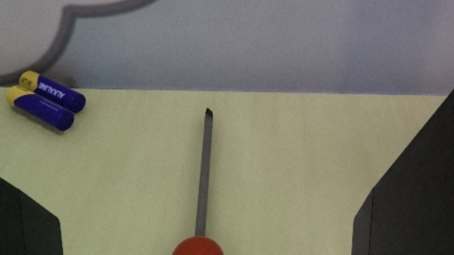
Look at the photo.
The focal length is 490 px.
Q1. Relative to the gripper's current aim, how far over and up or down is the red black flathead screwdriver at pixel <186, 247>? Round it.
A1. Left 1 in and down 3 in

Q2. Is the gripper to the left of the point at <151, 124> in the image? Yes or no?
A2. No

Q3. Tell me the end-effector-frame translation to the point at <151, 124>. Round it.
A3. Left 2 in, down 2 in and forward 9 in

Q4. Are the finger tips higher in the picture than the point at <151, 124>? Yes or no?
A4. No

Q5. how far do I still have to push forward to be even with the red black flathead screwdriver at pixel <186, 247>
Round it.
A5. 4 in

